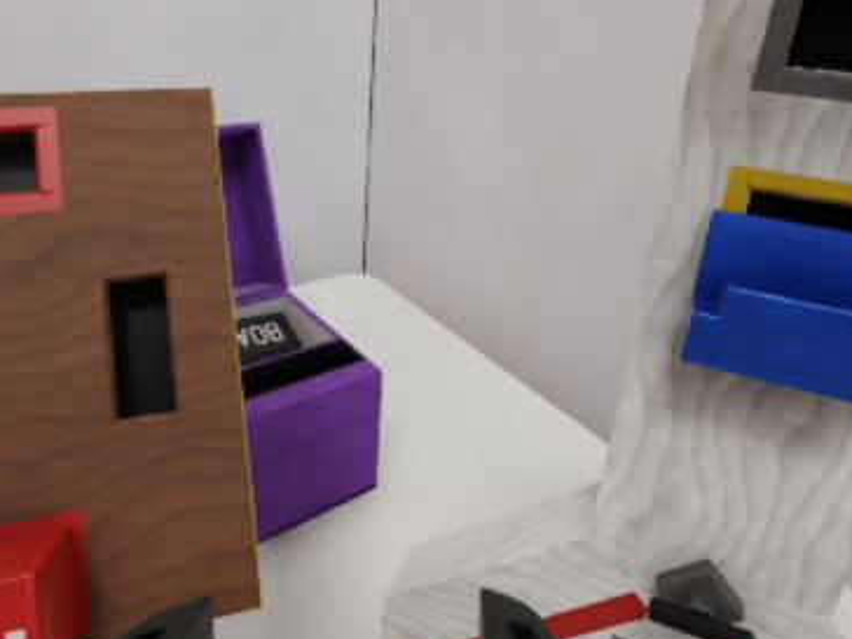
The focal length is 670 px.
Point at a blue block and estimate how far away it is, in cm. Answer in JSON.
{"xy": [796, 319], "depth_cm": 13.0}
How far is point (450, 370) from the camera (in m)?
0.58
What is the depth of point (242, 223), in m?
0.52
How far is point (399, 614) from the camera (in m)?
0.22
